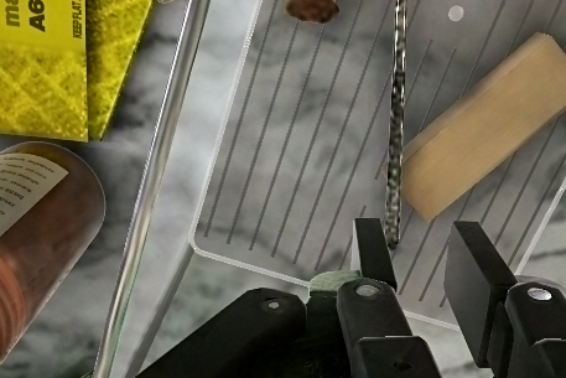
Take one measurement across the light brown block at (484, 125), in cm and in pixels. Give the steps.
Real size ≈ 2.8 cm
Edges: (462, 97), (509, 156)
Size in pixels = √((509 − 462)² + (156 − 97)²) = 75 px
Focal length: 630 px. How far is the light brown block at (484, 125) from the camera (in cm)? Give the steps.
Depth = focal length × real size / size in pixels = 630 × 2.8 / 75 = 23.5 cm
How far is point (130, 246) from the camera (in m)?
0.12
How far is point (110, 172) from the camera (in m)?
0.25
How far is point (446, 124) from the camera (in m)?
0.23
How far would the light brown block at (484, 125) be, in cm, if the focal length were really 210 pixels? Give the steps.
Depth = focal length × real size / size in pixels = 210 × 2.8 / 75 = 7.8 cm
